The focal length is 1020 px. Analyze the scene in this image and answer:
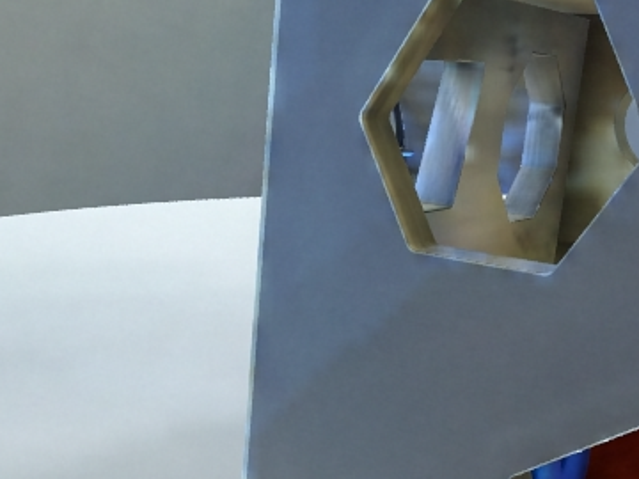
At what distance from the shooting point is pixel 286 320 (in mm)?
174

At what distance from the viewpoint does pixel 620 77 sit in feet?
0.886

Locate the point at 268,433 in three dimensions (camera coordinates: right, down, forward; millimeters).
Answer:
(-9, 34, 178)

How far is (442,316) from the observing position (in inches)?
6.22

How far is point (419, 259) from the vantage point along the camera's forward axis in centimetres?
15.9

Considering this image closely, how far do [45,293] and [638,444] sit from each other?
332 mm

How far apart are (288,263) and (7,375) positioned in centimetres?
20.2

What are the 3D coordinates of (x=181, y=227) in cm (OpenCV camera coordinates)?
(-9.2, -0.7, 68.5)

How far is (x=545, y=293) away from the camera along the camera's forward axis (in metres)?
0.149

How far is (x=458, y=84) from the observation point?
0.736 feet

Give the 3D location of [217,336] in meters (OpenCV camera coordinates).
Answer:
(-0.042, 0.040, 0.417)

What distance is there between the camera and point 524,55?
0.785ft

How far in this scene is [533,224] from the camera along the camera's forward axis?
0.264 metres

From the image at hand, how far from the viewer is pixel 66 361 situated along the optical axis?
0.364m
